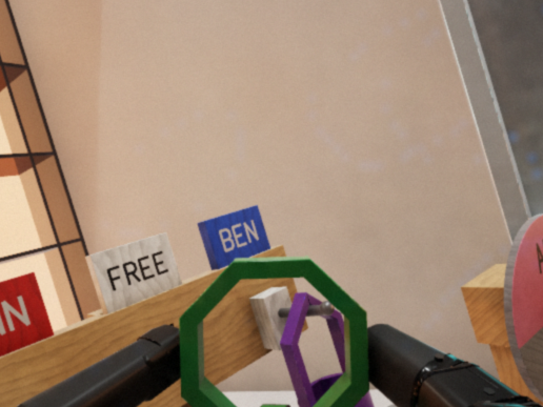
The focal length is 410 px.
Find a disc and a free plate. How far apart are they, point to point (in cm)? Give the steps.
Disc: at (530, 269), depth: about 23.5 cm
Free plate: at (113, 279), depth: about 21.8 cm
Gap across the image: about 23.3 cm
Depth gap = 23.5 - 21.8 = 1.7 cm
Total distance = sqrt(gap across the image^2 + depth gap^2) = sqrt(23.3^2 + 1.7^2) = 23.4 cm
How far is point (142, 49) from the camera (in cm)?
55.0
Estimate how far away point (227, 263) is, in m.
0.263
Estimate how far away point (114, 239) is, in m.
0.644
